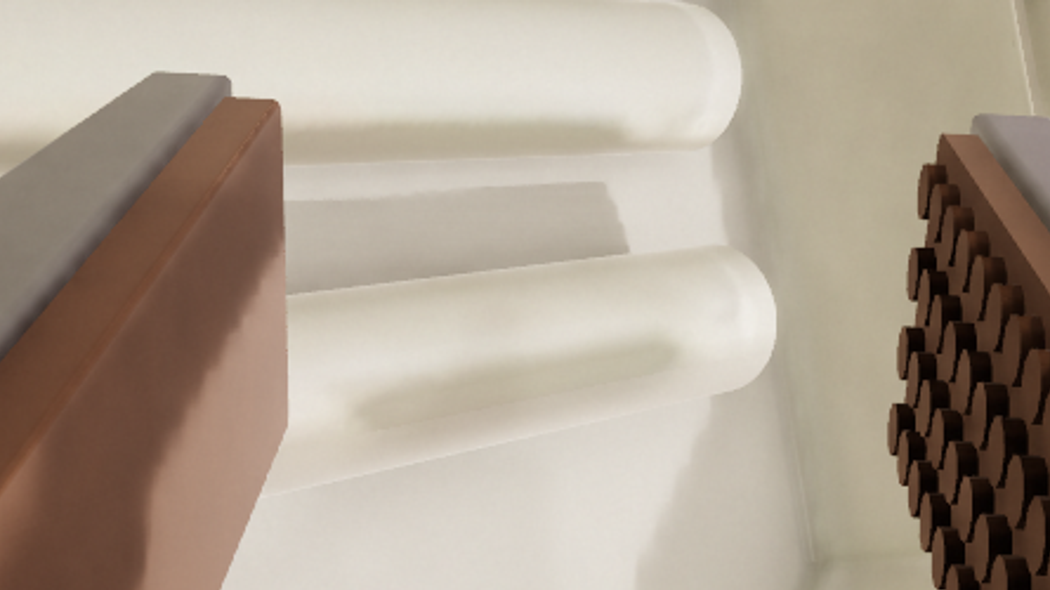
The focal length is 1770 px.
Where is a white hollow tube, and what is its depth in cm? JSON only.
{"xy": [456, 383], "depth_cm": 24.8}
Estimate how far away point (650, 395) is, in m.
0.29
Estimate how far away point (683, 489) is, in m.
0.32
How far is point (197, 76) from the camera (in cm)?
9.8
